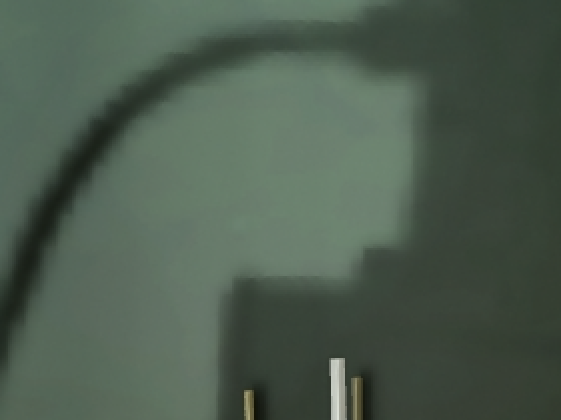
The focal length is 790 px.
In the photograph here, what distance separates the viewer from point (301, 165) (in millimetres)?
160

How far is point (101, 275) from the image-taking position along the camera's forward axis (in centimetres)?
16.4

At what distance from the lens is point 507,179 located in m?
0.154

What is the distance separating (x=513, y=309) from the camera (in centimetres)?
15.3

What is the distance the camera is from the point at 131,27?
0.543 feet

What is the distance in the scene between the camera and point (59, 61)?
16.7 centimetres

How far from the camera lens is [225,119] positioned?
0.532 feet

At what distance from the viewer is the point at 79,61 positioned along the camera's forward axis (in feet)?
0.547

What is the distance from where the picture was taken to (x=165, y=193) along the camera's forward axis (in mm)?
163
